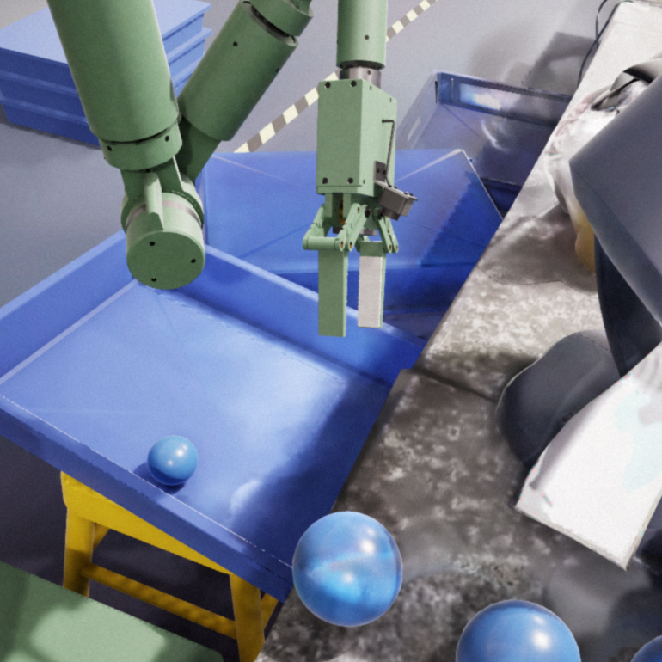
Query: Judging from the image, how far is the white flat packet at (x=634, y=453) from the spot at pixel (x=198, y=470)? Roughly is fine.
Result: ~65 centimetres.
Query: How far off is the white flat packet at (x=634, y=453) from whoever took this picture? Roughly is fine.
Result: ~50 centimetres.
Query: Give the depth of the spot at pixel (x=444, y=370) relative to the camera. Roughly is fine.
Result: ~63 centimetres.
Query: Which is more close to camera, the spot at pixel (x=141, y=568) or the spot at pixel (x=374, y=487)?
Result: The spot at pixel (x=374, y=487).
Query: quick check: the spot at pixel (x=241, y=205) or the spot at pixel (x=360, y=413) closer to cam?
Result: The spot at pixel (x=360, y=413).
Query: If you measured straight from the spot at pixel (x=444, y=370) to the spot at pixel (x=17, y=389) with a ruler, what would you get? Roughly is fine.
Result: ~73 centimetres.
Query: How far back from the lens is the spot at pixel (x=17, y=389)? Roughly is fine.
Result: ~112 centimetres.
